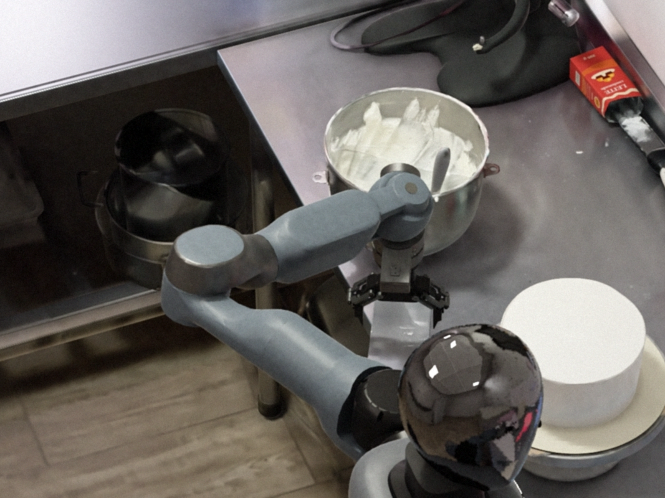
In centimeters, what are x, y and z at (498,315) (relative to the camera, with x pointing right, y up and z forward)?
(25.0, -10.0, 446.4)

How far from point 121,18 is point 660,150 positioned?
0.940m

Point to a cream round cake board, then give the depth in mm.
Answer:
[594,441], 4123 mm

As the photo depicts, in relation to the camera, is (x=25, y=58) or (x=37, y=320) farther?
(x=37, y=320)

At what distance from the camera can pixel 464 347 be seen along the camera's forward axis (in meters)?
3.426

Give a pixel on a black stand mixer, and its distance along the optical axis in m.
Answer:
(502, 65), 4.809 m

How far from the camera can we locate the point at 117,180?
5.391m

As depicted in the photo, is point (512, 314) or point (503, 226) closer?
point (512, 314)

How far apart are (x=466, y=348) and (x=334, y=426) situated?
0.432 meters

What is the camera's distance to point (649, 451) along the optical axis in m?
4.269

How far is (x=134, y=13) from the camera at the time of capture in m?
4.968

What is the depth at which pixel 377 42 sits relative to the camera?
487.7 cm

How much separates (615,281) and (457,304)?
0.245 meters

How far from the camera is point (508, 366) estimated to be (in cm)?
343.0

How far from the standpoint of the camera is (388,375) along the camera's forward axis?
379.8 cm

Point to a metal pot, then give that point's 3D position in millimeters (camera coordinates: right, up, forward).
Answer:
[174,213], at (-281, 64, 5297)

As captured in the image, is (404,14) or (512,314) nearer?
(512,314)

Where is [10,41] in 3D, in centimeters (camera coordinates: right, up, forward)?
(-53.1, 34.3, 492.0)

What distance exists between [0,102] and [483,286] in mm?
871

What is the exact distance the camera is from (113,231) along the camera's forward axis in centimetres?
535.0
